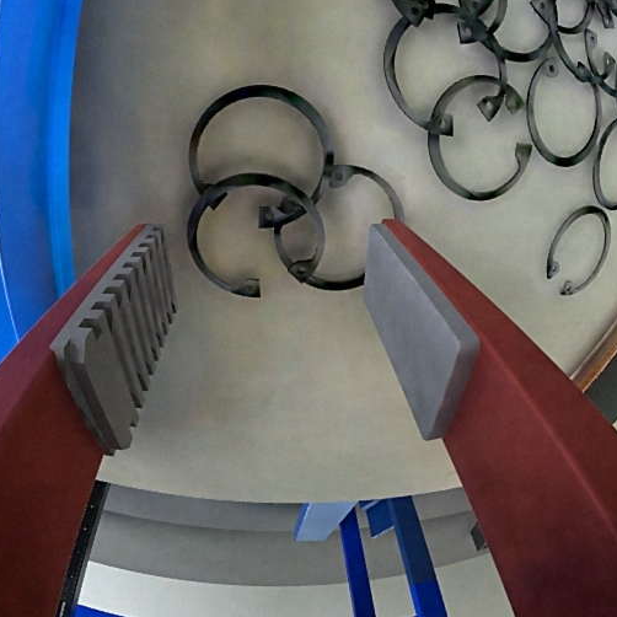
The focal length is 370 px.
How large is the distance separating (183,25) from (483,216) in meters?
0.096

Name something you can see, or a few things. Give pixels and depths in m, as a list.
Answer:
- ring (305, 274): 0.096 m

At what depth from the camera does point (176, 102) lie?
0.073m

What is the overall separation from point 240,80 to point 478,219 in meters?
0.076

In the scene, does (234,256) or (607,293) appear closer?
(234,256)

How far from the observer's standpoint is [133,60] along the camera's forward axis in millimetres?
65

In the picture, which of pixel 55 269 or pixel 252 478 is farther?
pixel 252 478

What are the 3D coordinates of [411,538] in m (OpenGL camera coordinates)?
(0.299, -0.681, -0.902)

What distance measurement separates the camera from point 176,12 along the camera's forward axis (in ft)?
0.198

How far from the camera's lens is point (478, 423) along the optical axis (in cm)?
3.9

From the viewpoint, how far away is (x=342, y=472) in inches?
6.19

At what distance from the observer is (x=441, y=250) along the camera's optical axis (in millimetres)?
101

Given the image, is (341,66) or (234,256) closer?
(341,66)

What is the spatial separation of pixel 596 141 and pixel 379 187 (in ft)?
0.271

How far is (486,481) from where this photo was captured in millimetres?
37

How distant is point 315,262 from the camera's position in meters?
0.094

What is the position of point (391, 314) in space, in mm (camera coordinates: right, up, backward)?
(14, -1, -62)

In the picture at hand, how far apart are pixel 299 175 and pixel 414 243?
3.9 centimetres
